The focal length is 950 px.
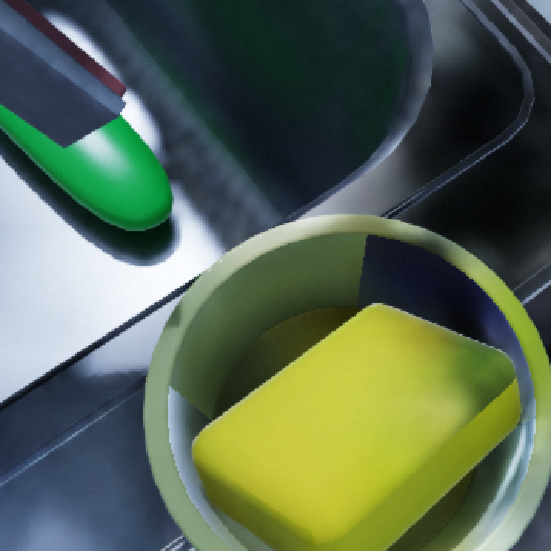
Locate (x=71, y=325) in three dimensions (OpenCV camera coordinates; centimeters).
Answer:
(-9.6, 2.4, 46.5)

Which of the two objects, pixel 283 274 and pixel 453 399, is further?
pixel 283 274

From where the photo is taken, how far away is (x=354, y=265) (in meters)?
0.223

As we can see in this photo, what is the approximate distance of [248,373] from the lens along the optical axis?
0.763ft

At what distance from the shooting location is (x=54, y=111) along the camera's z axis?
18.8 centimetres

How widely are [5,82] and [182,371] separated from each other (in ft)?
0.223

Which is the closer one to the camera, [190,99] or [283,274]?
[283,274]

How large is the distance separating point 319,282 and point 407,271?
0.071 ft

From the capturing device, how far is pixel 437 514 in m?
0.219

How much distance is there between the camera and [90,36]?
20.57 inches

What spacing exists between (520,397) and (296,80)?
214 mm

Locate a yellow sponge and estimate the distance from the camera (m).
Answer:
(277, 460), 0.185 m

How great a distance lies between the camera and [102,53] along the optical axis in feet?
1.702

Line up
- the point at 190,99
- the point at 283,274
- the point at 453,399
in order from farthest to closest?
the point at 190,99 → the point at 283,274 → the point at 453,399

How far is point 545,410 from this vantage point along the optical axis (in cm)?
19.8

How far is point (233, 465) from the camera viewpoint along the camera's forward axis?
18.9 cm

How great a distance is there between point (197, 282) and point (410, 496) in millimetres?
66

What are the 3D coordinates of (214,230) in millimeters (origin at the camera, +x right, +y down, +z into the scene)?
(-30, -22, 480)
